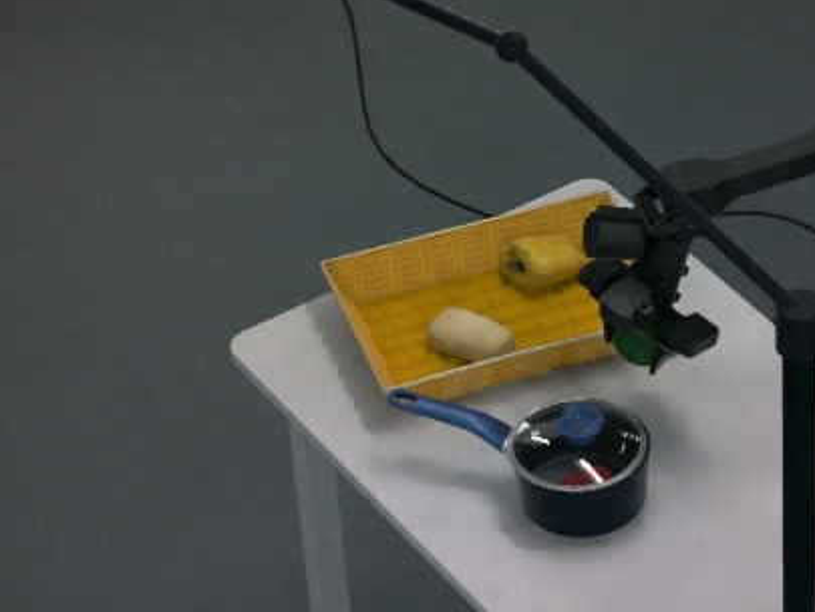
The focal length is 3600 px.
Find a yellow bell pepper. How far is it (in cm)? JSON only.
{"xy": [522, 258], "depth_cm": 472.9}
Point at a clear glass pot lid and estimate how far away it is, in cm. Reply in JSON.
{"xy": [552, 435], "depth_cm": 438.7}
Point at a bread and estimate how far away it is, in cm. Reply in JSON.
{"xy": [463, 341], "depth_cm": 463.1}
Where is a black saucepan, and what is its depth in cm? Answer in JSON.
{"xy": [560, 520], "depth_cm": 437.3}
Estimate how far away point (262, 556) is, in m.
5.49
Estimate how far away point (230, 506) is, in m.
5.58
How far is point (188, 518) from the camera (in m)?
5.57
